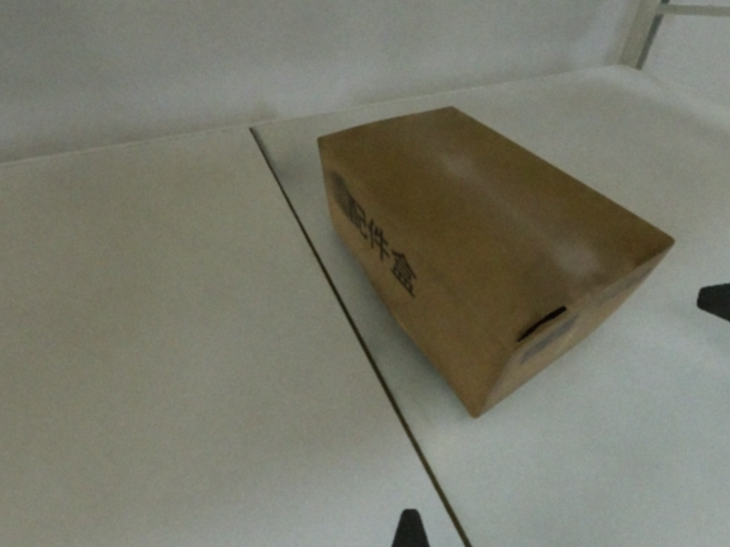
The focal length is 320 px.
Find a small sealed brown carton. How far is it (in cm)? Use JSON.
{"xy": [501, 262], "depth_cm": 13.7}
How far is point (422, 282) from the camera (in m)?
0.146
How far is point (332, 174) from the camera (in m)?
0.196
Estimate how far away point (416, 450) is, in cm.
15.3
